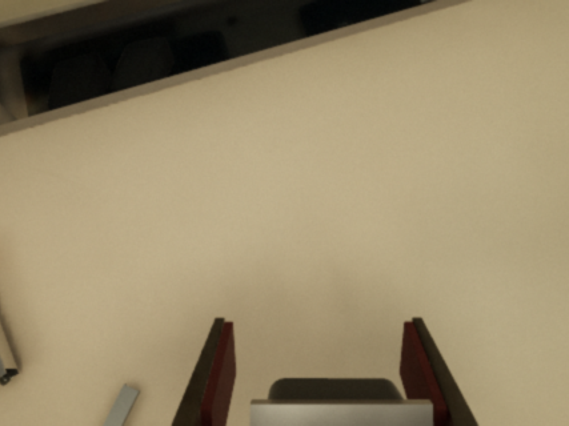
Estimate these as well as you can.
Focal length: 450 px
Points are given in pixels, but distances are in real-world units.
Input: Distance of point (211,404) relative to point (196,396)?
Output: around 0.5 cm
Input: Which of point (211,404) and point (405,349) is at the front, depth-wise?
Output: point (211,404)
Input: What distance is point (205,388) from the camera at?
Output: around 13.0 cm
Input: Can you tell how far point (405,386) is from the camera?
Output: around 15.6 cm
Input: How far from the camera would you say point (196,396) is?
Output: around 12.6 cm
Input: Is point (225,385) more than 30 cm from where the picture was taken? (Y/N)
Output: N
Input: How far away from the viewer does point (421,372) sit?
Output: around 13.5 cm
